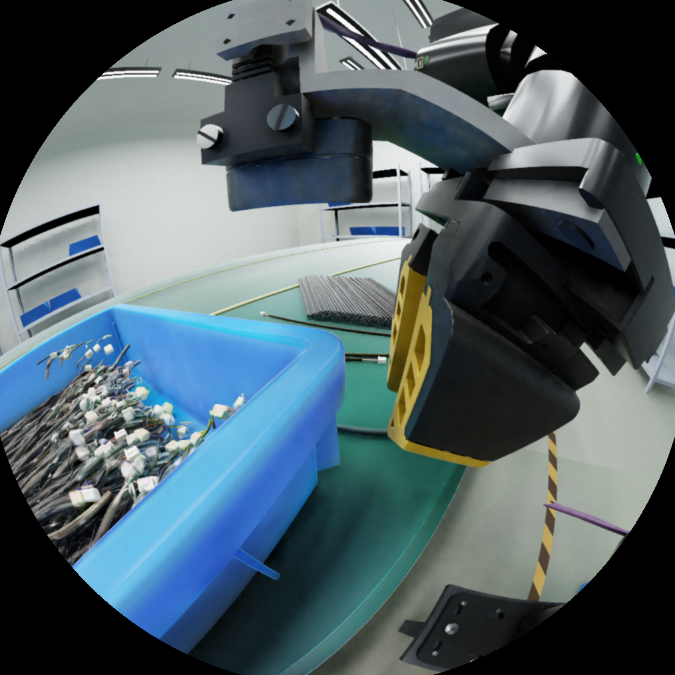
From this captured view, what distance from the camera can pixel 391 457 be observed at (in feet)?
0.390

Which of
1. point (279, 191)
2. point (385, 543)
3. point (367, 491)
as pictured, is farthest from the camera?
point (367, 491)

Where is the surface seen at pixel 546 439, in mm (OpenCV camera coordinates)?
(981, 482, 769)

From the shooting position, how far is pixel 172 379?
144 millimetres

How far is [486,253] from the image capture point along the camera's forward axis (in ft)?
0.112

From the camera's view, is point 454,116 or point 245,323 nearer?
point 454,116

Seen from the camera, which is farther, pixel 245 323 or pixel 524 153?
pixel 245 323

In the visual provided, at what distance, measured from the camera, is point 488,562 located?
0.408m

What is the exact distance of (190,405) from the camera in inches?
5.65

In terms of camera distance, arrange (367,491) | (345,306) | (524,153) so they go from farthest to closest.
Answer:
1. (345,306)
2. (367,491)
3. (524,153)

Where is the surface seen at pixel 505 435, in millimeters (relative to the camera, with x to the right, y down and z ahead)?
(47, 27, 52)

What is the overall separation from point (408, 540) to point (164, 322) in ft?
0.564

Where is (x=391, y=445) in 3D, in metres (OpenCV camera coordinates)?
(0.031, 0.062, 0.126)

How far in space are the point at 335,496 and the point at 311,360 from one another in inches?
3.05

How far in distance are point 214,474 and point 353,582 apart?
0.081 m

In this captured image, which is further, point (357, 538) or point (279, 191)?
point (357, 538)

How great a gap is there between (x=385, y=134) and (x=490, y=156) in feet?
0.140

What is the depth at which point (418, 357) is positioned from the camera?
0.064 m

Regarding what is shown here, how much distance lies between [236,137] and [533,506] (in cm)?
110.3

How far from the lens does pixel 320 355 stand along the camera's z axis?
0.229 ft

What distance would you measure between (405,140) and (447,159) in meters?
0.015

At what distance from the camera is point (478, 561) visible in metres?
0.422

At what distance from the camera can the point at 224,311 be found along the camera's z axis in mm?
368
